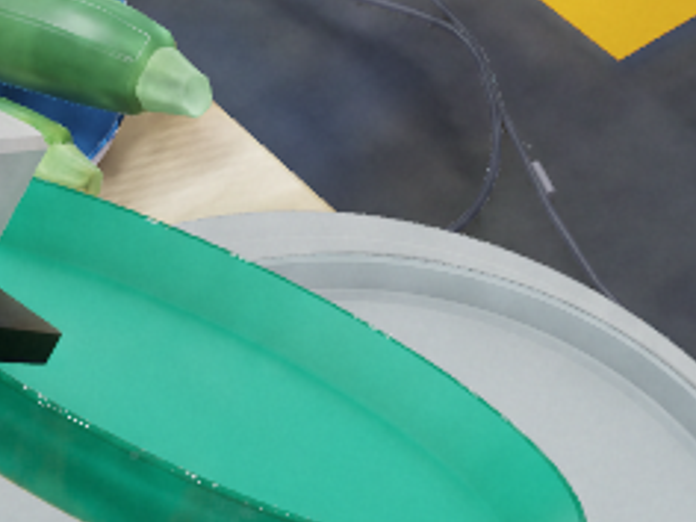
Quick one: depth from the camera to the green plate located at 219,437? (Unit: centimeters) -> ~44.7 centimetres.
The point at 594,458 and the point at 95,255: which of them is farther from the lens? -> The point at 594,458.
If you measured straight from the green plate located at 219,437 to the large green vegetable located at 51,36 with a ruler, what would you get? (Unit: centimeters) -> ~31.8 centimetres.
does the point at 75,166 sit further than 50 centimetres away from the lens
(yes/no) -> Yes.
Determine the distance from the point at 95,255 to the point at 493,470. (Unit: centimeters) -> ~11.9 centimetres.
